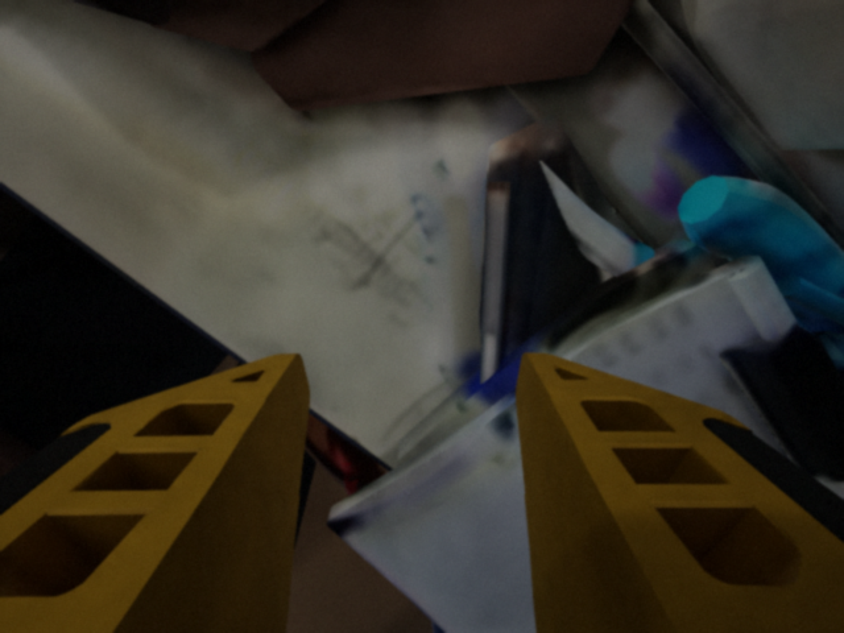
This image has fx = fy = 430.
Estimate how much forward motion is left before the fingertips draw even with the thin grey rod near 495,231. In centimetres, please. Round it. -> About 5 cm.
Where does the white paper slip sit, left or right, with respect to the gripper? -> Right.
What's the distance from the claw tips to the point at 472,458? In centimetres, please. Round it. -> About 5 cm.
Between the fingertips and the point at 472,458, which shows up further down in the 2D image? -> The point at 472,458.
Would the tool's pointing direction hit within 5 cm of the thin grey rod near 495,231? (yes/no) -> Yes.
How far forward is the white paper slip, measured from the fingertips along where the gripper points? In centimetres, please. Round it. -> About 5 cm.
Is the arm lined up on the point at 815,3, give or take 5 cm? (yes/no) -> No.
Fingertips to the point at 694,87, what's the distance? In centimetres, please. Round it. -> About 10 cm.
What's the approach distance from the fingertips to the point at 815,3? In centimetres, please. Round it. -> About 4 cm.
